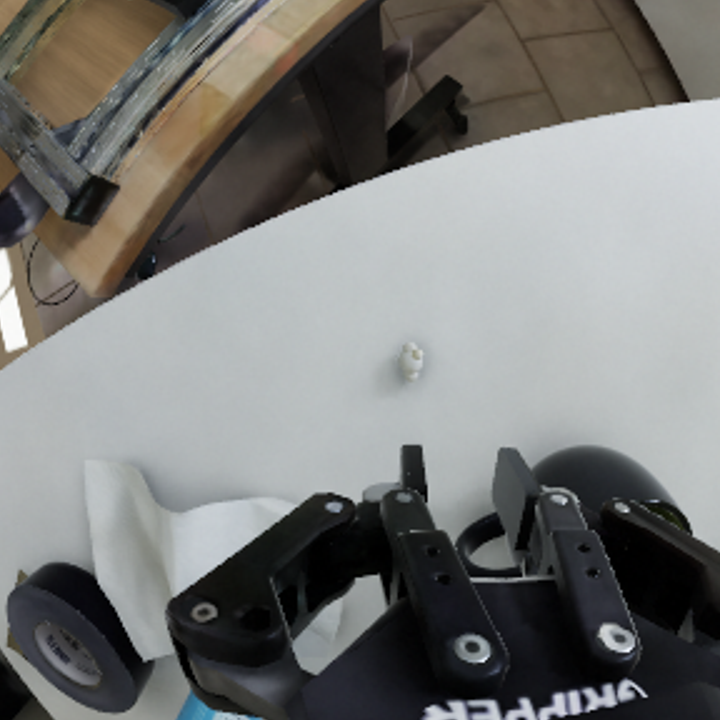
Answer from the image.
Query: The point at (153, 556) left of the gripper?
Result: Yes.
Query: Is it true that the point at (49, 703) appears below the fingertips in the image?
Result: Yes.
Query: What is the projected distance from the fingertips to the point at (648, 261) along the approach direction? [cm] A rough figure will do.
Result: 14 centimetres.
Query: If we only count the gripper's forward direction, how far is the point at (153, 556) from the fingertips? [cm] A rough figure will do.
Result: 11 centimetres.
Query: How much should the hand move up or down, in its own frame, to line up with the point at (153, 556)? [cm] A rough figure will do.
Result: Down: 14 centimetres.
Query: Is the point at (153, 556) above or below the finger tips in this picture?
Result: Below.
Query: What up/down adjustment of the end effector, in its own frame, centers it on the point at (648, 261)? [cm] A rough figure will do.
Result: Up: 9 centimetres.
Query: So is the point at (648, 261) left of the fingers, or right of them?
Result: Right.
